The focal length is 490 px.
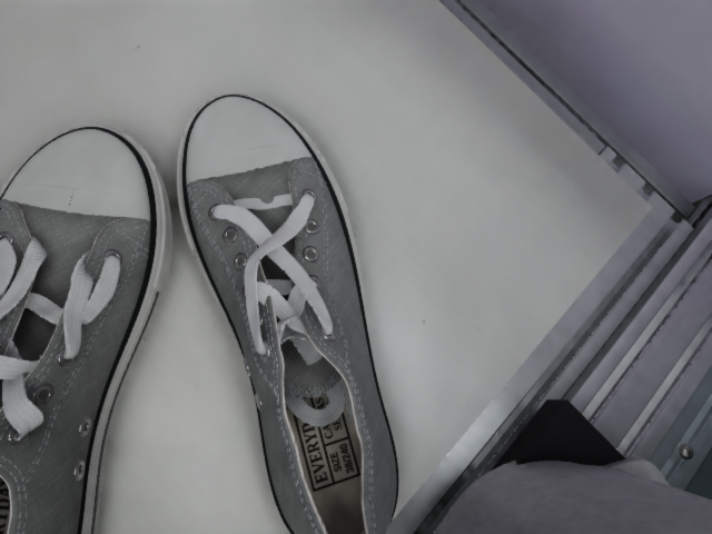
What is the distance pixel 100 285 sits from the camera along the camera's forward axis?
22.1cm

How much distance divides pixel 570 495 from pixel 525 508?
2.1 centimetres

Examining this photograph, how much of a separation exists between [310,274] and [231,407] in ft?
0.29

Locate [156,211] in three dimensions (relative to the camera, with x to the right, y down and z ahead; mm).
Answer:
(-106, -29, 260)

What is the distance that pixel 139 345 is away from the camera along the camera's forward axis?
263mm

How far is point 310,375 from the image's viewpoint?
0.24m

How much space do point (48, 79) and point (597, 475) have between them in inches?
15.09

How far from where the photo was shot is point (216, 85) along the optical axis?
1.030ft

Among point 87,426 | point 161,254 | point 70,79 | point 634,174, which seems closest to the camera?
point 87,426

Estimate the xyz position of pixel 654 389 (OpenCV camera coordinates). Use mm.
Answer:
(195, 80, 318)

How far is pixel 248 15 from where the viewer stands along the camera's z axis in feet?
1.08

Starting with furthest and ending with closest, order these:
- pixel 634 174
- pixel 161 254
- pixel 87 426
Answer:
1. pixel 634 174
2. pixel 161 254
3. pixel 87 426

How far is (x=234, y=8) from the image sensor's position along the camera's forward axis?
330mm

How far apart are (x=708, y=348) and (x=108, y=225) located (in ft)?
1.25

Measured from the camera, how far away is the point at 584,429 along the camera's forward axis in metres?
0.28

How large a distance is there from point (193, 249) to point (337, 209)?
83 millimetres

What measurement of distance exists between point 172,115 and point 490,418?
0.27 metres

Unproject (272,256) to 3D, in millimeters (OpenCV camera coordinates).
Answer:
(-41, -5, 236)

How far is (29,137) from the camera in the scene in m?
0.28

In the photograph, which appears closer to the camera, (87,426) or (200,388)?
(87,426)

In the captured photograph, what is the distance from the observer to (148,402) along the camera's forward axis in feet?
0.86

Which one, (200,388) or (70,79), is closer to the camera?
(200,388)

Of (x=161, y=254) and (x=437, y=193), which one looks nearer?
(x=161, y=254)
